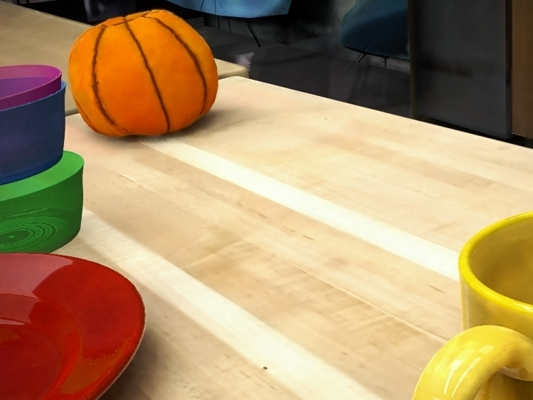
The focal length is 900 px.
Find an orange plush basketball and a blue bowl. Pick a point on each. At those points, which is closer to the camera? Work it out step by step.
Orange plush basketball: pixel (123, 90), depth ≈ 80.8 cm
Blue bowl: pixel (22, 131), depth ≈ 56.3 cm
Compare the depths: 56.3 < 80.8
Closer to the camera: blue bowl
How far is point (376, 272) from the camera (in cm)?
53.2
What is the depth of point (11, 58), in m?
1.311
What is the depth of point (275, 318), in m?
0.490
